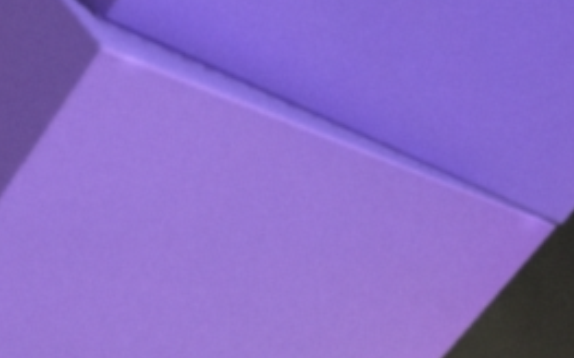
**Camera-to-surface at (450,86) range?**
17.0 cm

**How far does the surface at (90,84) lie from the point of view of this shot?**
11.9 cm

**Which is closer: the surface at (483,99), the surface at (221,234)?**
The surface at (221,234)

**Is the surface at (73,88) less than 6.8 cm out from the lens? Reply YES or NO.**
NO

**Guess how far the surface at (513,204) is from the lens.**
20.5 cm

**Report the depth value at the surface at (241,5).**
13.4 cm

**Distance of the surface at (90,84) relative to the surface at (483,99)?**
8.0 cm

